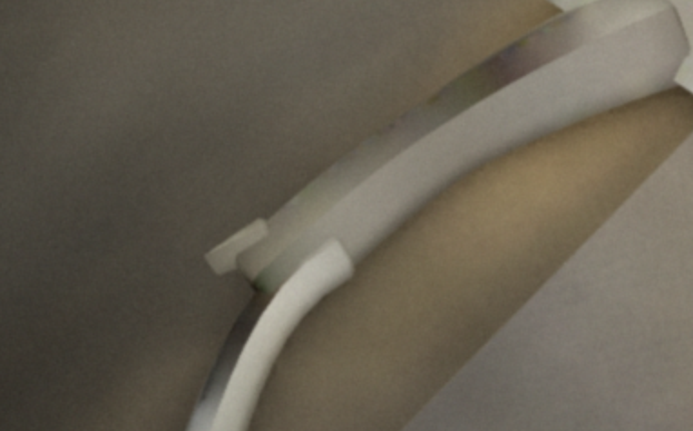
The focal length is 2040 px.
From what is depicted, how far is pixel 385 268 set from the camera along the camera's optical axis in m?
0.290

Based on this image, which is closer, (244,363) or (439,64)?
(244,363)

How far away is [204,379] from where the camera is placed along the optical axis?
0.281m

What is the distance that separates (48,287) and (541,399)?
0.070 meters

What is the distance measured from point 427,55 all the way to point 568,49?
0.021 metres

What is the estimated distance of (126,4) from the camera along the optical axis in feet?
0.853

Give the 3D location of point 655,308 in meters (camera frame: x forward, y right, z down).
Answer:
(0.291, 0.044, 0.013)

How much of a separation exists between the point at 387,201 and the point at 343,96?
0.017 meters

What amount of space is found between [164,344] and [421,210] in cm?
4.2

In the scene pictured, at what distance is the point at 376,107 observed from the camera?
294mm

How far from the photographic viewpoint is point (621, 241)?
11.60 inches

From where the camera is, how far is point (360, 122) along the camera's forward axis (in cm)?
29.3

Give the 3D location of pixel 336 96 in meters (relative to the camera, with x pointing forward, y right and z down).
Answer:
(0.292, -0.001, -0.017)

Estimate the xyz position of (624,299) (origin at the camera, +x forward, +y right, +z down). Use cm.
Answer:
(29.1, 4.0, 1.2)

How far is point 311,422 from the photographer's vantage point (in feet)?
0.921

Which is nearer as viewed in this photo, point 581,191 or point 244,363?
point 244,363

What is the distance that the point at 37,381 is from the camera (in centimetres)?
27.3

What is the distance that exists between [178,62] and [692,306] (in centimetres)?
8.1

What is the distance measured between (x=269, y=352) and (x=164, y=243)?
0.068 ft

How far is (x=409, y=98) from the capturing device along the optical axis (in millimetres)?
296
